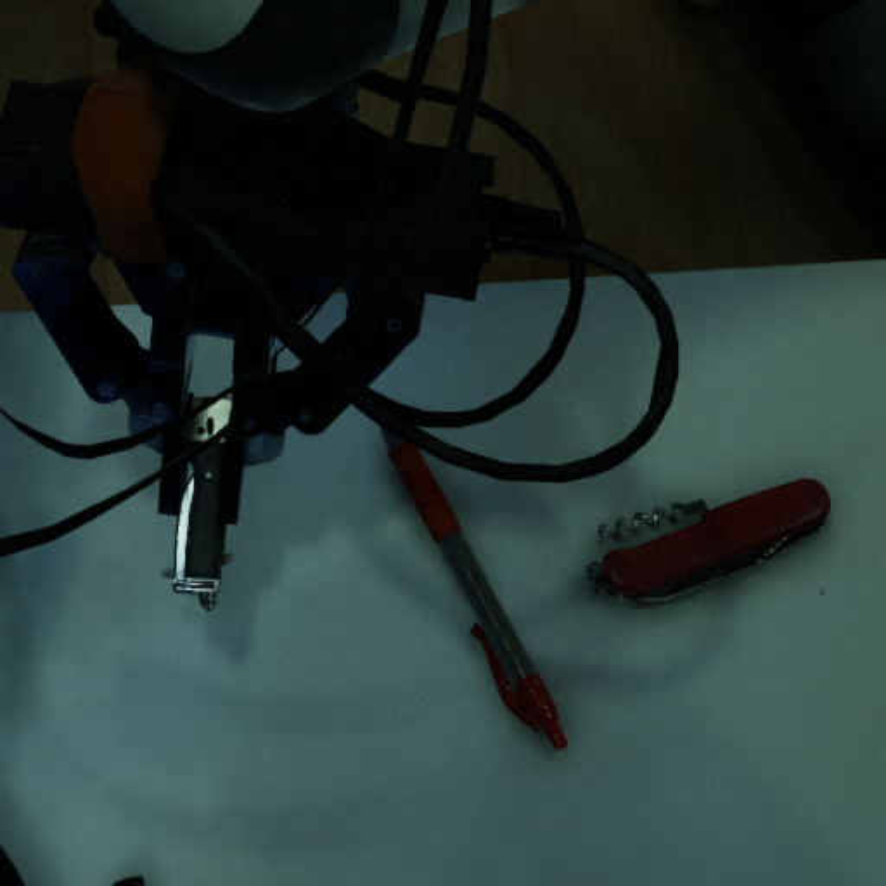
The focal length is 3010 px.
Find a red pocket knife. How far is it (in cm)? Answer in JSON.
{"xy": [783, 521], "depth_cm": 110.6}
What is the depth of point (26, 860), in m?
1.07
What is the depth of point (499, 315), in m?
1.14
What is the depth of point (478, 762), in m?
1.09
